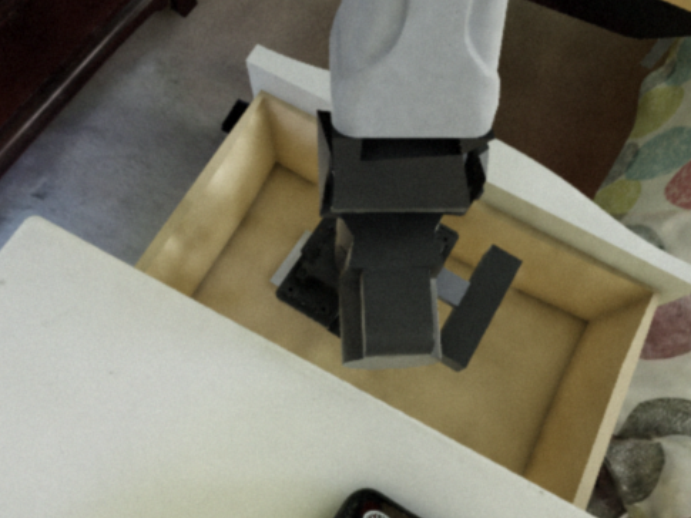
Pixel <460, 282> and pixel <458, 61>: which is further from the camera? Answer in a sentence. Pixel <460, 282> is the more distant one.
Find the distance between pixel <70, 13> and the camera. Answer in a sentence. I'd say 99.8 cm.
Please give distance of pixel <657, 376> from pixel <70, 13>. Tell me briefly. Around 113.7 cm.
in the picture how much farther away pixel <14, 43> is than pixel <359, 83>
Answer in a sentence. It's 74.1 cm deeper.
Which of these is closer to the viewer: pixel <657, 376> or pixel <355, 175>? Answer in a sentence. Pixel <355, 175> is the nearer one.
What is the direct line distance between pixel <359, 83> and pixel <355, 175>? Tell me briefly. ~5.1 cm
